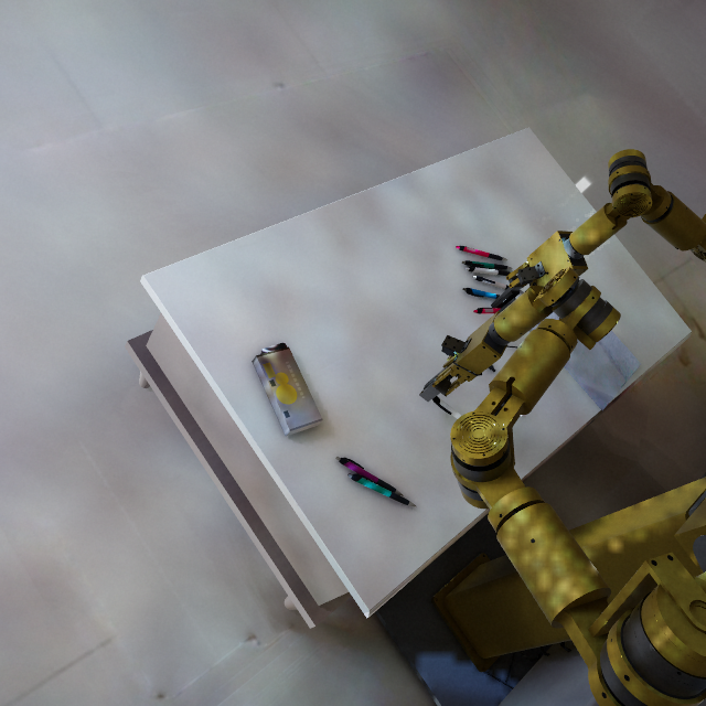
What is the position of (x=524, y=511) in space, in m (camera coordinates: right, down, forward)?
(0.213, 0.197, 0.935)

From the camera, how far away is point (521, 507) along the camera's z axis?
3.258 feet

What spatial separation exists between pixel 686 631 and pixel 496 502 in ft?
0.946

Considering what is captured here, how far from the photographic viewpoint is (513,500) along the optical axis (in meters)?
0.951

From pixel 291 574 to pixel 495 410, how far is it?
2.112ft

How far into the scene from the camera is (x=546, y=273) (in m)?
1.414

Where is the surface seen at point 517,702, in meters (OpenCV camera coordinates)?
(0.327, 0.692, 1.491)

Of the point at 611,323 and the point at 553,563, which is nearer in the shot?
the point at 553,563

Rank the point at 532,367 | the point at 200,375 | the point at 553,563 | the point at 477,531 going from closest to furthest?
the point at 553,563, the point at 532,367, the point at 200,375, the point at 477,531

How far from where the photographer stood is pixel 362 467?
1.311m

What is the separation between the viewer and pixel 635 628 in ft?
2.485

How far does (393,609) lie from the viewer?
1.659m

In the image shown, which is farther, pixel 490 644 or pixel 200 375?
pixel 490 644

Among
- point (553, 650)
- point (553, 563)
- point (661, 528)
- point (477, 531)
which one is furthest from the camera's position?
point (477, 531)

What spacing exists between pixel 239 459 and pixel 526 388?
648 millimetres

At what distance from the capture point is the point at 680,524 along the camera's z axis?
1156 millimetres

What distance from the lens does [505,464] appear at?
3.275 feet

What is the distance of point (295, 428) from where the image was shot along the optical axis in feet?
4.171

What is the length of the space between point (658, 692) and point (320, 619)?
803 mm

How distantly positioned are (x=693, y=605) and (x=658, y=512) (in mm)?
533

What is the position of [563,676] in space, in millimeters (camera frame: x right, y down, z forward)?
(408, 629, 1462)

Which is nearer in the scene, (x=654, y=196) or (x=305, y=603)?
(x=654, y=196)

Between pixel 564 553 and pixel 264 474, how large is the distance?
0.648 metres
